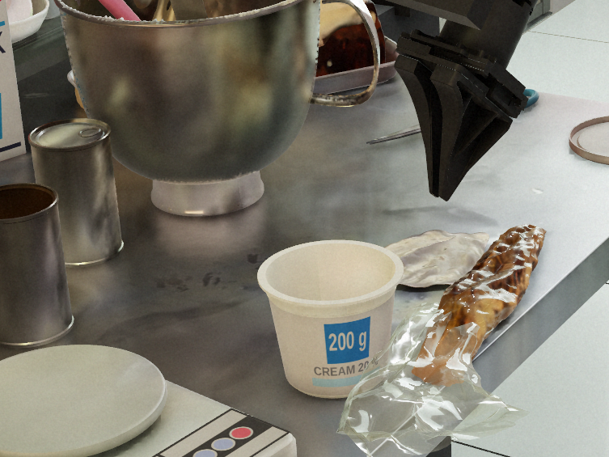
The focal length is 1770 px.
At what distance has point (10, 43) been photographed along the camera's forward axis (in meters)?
1.599

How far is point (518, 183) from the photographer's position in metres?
1.513

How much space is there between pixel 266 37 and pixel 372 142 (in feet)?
0.807

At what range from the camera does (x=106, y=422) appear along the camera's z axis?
1.110 metres

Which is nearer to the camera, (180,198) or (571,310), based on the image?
(571,310)

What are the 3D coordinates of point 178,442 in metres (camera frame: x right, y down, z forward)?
(-0.080, 0.135, 1.112)

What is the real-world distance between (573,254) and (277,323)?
300mm

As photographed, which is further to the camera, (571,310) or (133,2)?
(133,2)

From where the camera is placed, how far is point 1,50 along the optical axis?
1.594 metres

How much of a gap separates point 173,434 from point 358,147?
544 mm

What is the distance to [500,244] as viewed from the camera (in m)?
1.354

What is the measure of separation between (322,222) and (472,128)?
6.82 inches

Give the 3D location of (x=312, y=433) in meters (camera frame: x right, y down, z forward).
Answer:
(0.005, 0.134, 1.159)

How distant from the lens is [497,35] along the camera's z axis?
131.8cm

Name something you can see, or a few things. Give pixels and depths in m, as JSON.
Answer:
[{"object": "empty white plastic tub", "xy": [353, 281], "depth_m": 1.239}, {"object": "open tin can", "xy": [33, 260], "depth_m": 1.267}, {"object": "white kitchen scale", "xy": [43, 454], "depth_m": 1.083}, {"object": "pink silicone spatula", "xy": [114, 7], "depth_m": 1.481}]

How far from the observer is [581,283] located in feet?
4.509

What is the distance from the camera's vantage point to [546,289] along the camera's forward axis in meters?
1.327

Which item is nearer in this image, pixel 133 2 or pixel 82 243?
pixel 82 243
